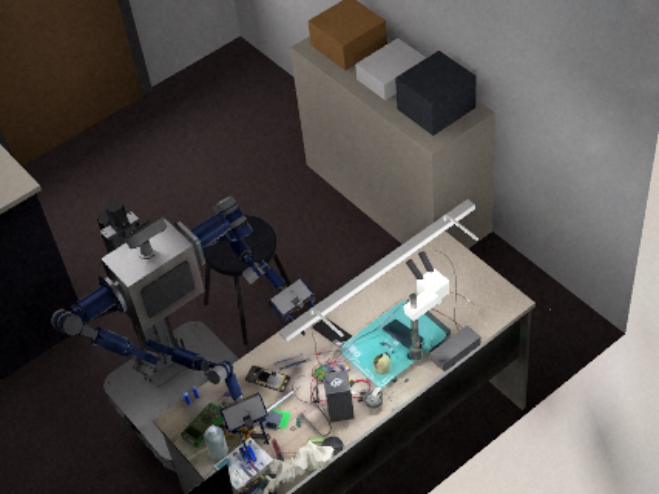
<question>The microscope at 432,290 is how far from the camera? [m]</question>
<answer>4.41 m</answer>
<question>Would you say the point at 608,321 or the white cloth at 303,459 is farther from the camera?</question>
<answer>the point at 608,321</answer>
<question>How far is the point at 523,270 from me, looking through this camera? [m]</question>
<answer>5.80 m</answer>
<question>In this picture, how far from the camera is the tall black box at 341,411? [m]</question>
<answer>4.42 m</answer>
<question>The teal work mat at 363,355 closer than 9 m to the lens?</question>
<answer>yes</answer>
